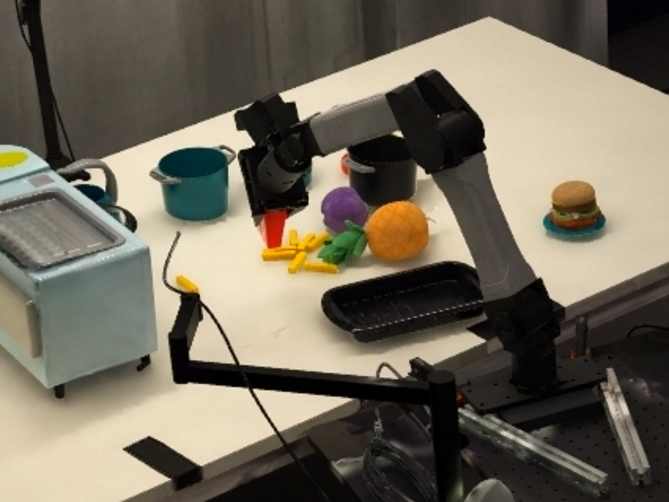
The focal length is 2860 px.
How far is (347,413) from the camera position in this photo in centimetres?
407.1

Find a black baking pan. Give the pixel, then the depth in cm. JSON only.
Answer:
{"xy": [370, 320], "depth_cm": 426.1}

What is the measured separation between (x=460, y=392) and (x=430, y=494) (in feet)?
1.080

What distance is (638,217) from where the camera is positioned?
450.9cm

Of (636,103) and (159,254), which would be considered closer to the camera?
(159,254)

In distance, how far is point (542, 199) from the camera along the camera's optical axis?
458.6cm

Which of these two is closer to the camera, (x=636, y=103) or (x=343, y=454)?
(x=343, y=454)

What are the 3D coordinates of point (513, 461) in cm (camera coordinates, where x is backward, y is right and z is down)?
(-386.3, 24.3, 28.5)

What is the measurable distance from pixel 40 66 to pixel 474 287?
865 millimetres

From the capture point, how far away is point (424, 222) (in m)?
4.412

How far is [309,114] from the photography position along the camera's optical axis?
4922 mm

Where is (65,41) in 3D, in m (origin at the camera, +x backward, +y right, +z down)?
(-4.896, -0.462, -0.359)

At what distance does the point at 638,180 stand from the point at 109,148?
3.210 ft

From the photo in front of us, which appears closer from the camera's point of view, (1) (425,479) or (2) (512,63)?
(1) (425,479)

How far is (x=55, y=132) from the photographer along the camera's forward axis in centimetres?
472.9

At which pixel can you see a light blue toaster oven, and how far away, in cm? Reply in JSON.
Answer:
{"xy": [60, 309], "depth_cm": 404.3}

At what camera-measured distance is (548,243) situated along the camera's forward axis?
14.605 ft

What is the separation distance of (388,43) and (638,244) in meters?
1.141

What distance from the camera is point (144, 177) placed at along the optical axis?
4.742 m

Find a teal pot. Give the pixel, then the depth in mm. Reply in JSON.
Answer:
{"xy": [206, 172], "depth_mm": 4652}
